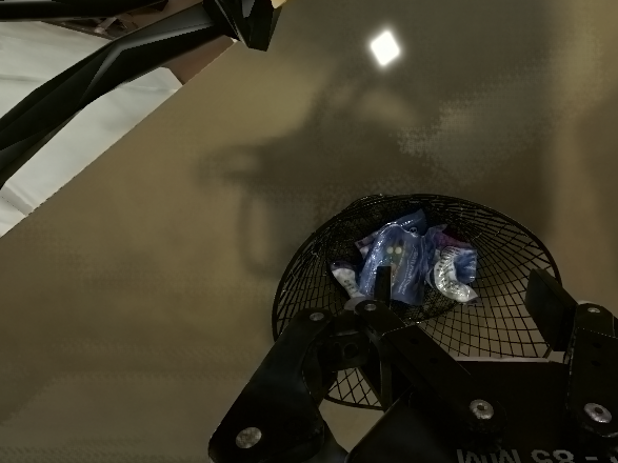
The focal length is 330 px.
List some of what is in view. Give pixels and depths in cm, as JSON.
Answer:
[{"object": "black wire basket", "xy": [378, 201], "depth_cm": 18.0}, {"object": "snack pack", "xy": [451, 278], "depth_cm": 23.1}]

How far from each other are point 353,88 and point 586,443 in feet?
0.87

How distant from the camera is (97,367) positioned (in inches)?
15.78

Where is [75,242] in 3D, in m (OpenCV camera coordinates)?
(-0.184, 0.015, 0.352)

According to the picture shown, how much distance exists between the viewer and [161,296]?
360 millimetres

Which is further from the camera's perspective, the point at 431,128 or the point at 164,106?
the point at 164,106

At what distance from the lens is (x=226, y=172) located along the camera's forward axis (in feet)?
1.01

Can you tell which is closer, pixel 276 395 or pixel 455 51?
pixel 276 395

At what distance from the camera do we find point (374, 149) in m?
0.28

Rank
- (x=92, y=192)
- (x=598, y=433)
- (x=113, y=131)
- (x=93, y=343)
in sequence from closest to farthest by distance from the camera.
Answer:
(x=598, y=433) → (x=92, y=192) → (x=93, y=343) → (x=113, y=131)

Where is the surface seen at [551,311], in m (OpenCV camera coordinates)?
(0.101, 0.033, 0.112)

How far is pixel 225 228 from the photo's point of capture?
1.068 feet

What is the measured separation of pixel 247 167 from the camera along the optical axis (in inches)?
11.96

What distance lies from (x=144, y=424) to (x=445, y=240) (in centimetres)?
40.3

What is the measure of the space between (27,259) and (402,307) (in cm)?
33.3

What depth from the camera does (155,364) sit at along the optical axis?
39.1cm

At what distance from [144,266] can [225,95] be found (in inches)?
6.71

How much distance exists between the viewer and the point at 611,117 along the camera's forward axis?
0.23 m
